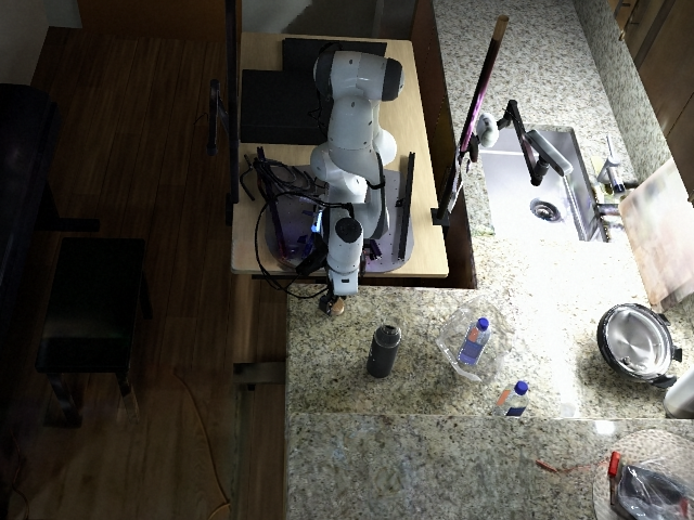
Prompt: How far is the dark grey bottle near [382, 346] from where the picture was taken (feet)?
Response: Looks like 6 feet.

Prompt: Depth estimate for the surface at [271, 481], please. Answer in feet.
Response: It's about 9 feet away.

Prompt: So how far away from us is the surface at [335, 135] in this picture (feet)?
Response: I'd estimate 6 feet.

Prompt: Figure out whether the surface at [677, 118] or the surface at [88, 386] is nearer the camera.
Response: The surface at [677, 118] is nearer the lens.

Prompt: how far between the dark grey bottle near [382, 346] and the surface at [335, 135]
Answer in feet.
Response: About 2 feet, straight-line.

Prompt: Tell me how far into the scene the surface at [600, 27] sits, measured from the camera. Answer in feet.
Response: 10 feet from the camera.

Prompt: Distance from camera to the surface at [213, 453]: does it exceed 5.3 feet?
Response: Yes.

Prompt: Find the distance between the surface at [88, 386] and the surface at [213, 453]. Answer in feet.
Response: approx 2 feet

